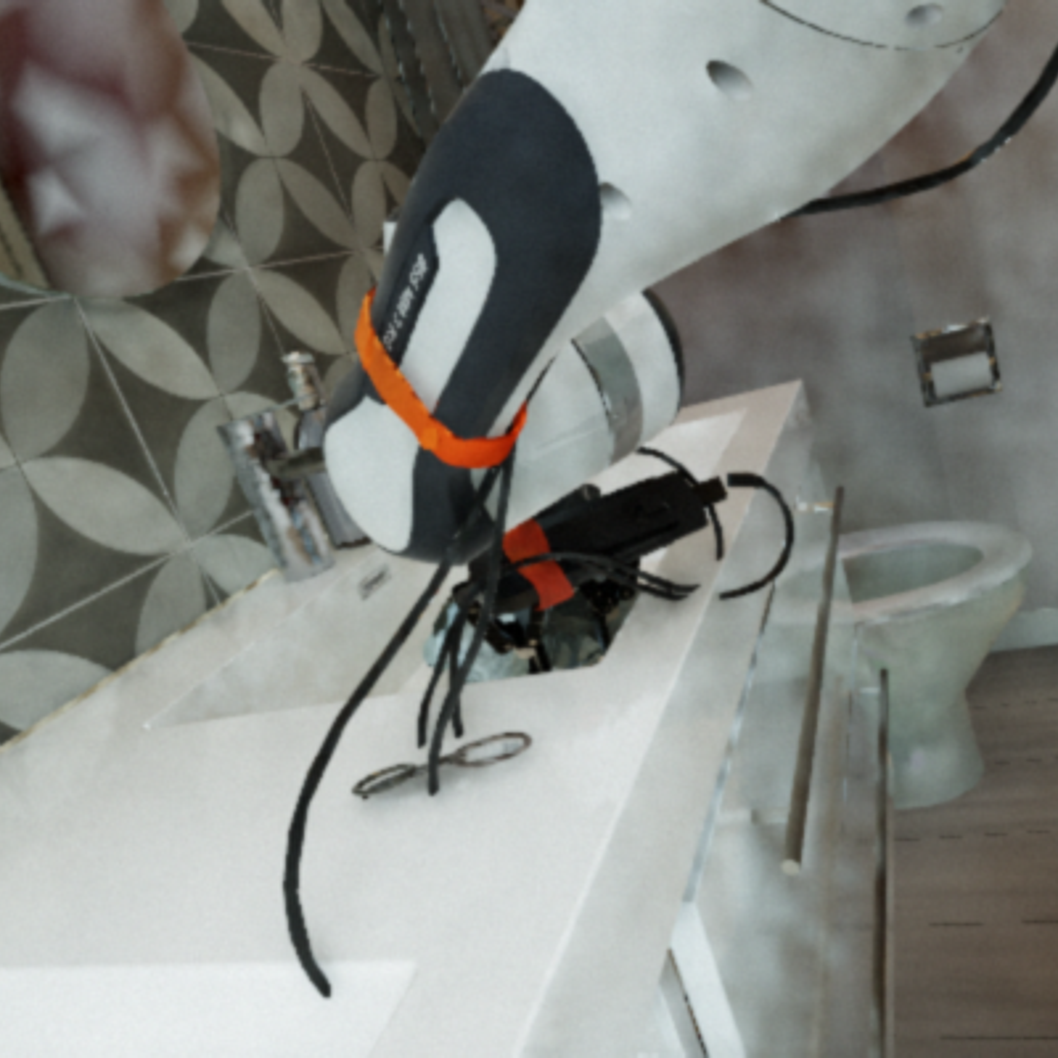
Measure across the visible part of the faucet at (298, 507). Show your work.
Real span ≈ 11.7 cm
Edges: (275, 455), (327, 571)
Span in pixels = √((327 − 275)² + (571 − 455)²) = 127 px
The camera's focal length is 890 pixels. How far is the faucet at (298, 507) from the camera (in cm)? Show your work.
Distance = focal length × real span ÷ span in pixels = 890 × 11.7 ÷ 127 = 82.0 cm
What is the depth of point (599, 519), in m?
0.516
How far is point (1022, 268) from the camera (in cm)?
174.0
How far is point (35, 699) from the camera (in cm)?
64.4
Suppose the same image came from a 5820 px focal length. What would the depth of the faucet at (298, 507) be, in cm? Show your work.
Distance = focal length × real span ÷ span in pixels = 5820 × 11.7 ÷ 127 = 536.2 cm
